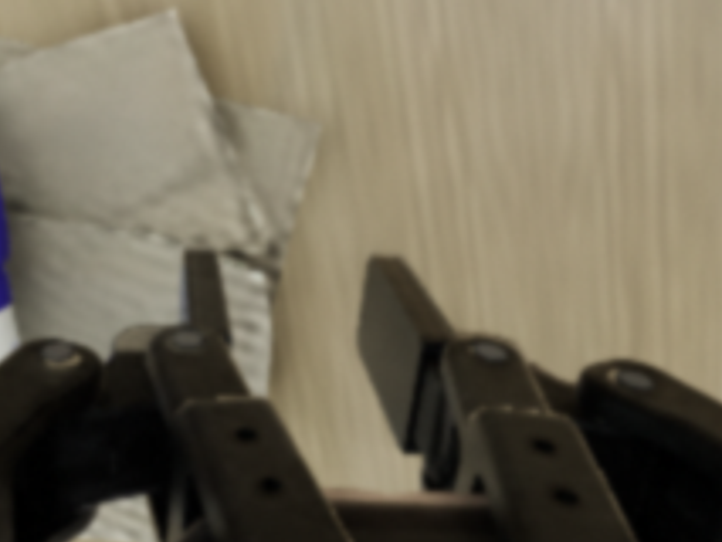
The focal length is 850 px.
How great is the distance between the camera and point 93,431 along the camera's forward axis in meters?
0.115

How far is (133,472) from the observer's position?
0.121 meters

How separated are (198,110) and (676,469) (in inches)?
4.75

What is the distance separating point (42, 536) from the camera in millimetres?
114

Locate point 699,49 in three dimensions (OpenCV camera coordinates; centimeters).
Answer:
(7.0, -4.9, 20.6)

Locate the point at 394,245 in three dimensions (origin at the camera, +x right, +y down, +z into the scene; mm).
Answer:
(6, -7, 220)

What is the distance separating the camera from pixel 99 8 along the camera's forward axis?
0.190 meters

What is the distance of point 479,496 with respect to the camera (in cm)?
10.9

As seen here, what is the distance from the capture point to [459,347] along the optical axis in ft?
0.447

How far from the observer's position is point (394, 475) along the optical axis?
24.8cm

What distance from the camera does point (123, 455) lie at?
0.119m

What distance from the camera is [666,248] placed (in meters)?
0.225

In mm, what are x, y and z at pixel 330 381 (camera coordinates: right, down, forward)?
(-10, 29, 235)
